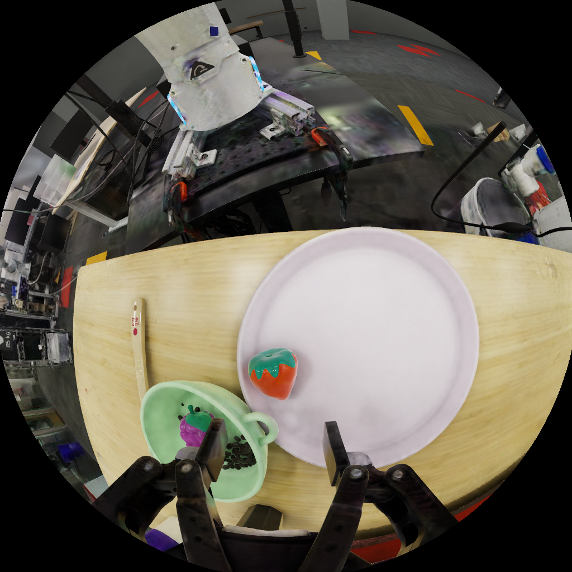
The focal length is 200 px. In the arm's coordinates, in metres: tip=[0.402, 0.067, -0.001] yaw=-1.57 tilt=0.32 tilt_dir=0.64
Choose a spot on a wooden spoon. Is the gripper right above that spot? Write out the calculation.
Wooden spoon: pixel (138, 346)
Where the gripper would land: (294, 389)
Gap right in the image ≈ -0.213 m
Gap up in the image ≈ 0.027 m
Image right, in the arm's axes = (cos(yaw), sin(yaw)) = (cos(-1.57), sin(-1.57)) = (0.001, -1.000)
Image up, in the arm's axes = (-sin(yaw), cos(yaw)) = (1.000, 0.001)
Move = gap right × image right + gap up × image up = -0.213 × (0.001, -1.000) + 0.027 × (1.000, 0.001) = (0.027, 0.213) m
Target = tip + move = (0.402, 0.067) + (0.027, 0.213) = (0.429, 0.280) m
Length of the move = √(0.027² + 0.213²) = 0.215 m
Lined up (within 0.02 m)? 0.215 ≥ 0.02, so no
